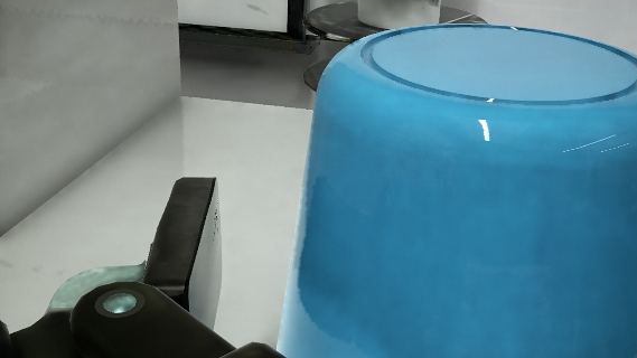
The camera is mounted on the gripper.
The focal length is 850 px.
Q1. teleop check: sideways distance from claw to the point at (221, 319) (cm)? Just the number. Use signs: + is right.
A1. -5.0

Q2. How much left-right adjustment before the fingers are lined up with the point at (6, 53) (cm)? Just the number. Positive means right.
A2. -11.2

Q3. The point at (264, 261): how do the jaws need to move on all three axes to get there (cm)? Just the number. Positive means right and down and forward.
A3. (-4.1, +5.0, +6.1)

